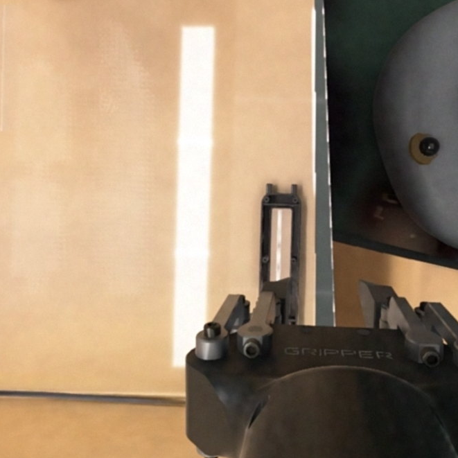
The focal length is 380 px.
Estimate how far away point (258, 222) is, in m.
0.315
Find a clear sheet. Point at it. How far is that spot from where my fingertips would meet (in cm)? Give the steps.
Where the fingertips would meet: pixel (324, 281), depth: about 23.1 cm
Clear sheet: pixel (10, 59), depth: about 32.9 cm
Forward = object depth - fingertip depth = 32.9 - 23.1 = 9.8 cm
Right of the fingertips: about -25.9 cm
Down from the fingertips: about -16.7 cm
Total distance = sqrt(forward^2 + right^2 + down^2) = sqrt(9.8^2 + (-25.9)^2 + (-16.7)^2) = 32.3 cm
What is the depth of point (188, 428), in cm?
11.4
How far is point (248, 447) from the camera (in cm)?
7.9
